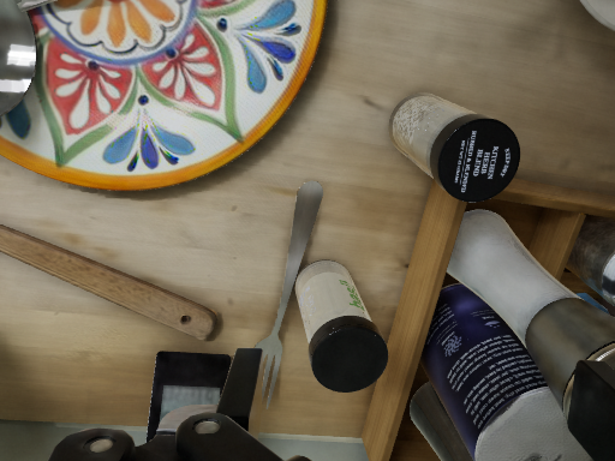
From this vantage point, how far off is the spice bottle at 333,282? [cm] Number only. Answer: 40.7
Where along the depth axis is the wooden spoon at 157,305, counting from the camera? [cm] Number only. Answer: 42.9
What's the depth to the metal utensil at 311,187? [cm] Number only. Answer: 41.9
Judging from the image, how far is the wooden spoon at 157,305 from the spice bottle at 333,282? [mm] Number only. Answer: 137
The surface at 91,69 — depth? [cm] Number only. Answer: 36.4
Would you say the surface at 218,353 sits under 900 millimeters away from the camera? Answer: Yes.
